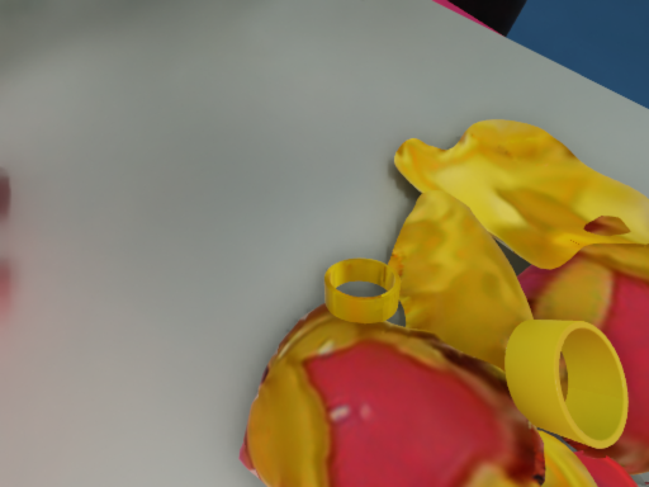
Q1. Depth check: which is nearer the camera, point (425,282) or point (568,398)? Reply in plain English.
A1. The nearer one is point (568,398).

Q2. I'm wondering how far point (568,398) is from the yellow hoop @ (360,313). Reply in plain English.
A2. 57 millimeters

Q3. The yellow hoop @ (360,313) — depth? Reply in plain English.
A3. Maybe 81 millimeters.

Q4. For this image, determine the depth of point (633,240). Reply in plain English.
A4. That's 79 millimeters.

